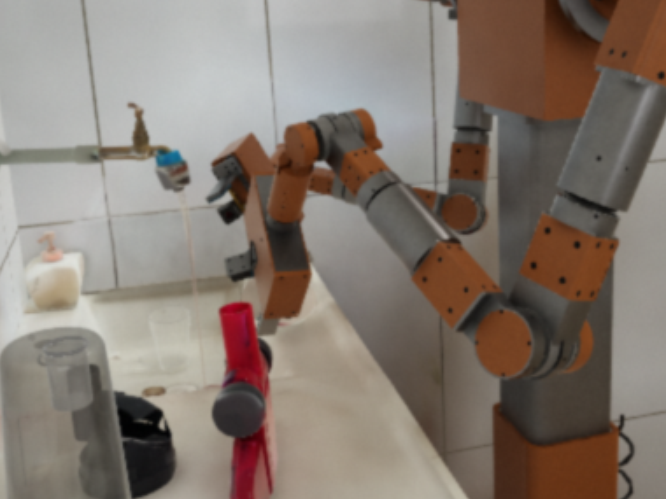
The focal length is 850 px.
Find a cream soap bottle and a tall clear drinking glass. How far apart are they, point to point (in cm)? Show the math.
Cream soap bottle: at (58, 293), depth ~ 141.8 cm
Tall clear drinking glass: at (172, 323), depth ~ 140.4 cm
Difference across the image ~ 20.0 cm
Depth difference = 141.8 - 140.4 = 1.4 cm
Distance = sqrt(difference across the image**2 + depth difference**2) = sqrt(20.0**2 + 1.4**2) = 20.0 cm
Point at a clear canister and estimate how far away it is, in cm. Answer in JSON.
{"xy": [48, 370], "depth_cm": 73.4}
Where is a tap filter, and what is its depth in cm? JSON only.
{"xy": [167, 167], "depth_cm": 116.7}
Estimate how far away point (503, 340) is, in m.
0.742
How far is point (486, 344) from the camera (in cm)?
75.4
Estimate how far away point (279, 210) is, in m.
0.953
